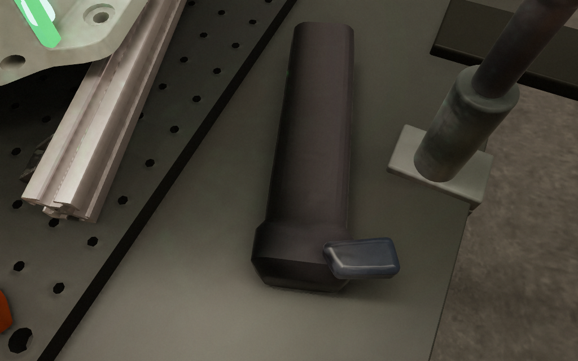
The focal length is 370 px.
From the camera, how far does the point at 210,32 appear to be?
0.840 feet

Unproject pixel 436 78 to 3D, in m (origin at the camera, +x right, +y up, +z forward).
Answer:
(0.100, 0.069, 0.249)

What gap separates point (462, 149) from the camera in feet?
0.567

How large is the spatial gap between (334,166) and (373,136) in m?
0.060

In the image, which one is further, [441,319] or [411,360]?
[441,319]

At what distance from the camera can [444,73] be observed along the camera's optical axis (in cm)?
25.1

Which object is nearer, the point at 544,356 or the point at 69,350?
the point at 69,350

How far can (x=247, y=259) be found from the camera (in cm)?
19.3

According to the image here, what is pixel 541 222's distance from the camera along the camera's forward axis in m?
0.986

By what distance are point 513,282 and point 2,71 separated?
3.480 ft

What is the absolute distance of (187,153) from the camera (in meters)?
0.218

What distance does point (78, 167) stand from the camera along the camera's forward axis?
0.583 feet

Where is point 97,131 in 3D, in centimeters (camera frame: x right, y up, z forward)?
(-9.8, 2.5, 18.7)

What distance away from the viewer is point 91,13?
0.200 meters

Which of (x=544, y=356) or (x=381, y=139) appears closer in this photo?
(x=381, y=139)

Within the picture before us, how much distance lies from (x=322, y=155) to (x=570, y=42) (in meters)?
0.205

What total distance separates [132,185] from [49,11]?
94mm

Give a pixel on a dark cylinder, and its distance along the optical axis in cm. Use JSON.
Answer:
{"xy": [319, 133], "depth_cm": 18.9}
